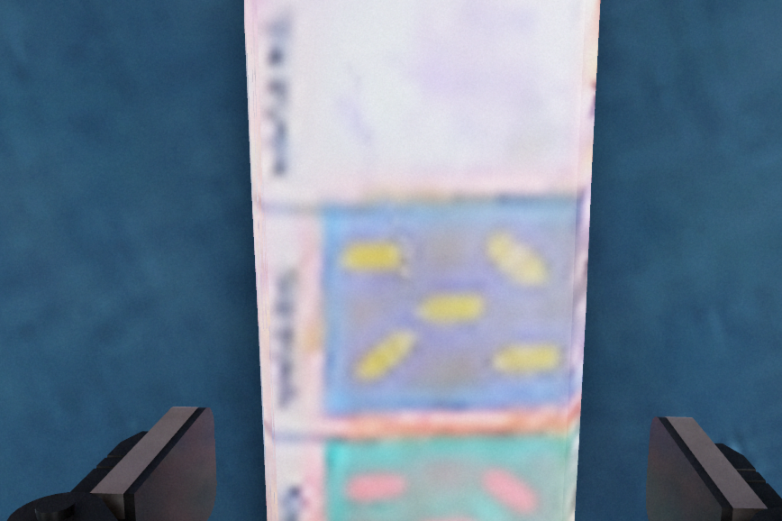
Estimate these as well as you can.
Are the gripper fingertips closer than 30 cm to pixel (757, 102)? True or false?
True.
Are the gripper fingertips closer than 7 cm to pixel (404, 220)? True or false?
True.
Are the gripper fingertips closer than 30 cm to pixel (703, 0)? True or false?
True.
